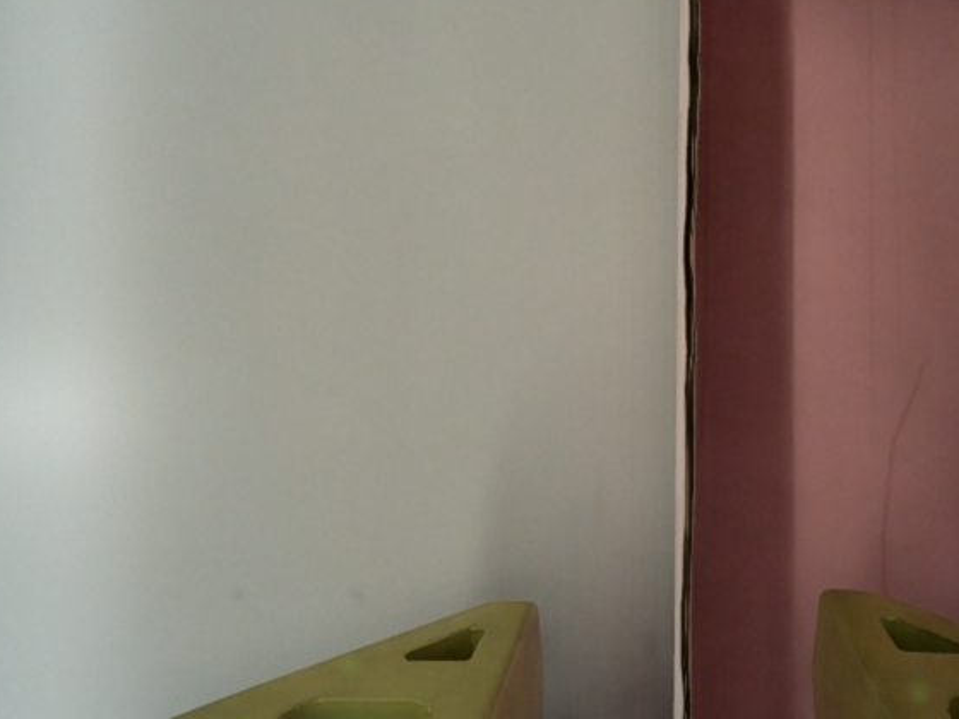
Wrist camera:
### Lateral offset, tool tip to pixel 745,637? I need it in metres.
right 0.009 m

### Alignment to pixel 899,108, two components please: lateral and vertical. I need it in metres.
right 0.031 m / up 0.036 m

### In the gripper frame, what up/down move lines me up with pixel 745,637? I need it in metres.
down 0.019 m

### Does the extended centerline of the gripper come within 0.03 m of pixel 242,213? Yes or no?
no

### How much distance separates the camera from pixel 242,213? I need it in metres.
about 0.120 m

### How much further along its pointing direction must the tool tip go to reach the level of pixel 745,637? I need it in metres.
about 0.017 m

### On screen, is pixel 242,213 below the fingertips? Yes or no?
no

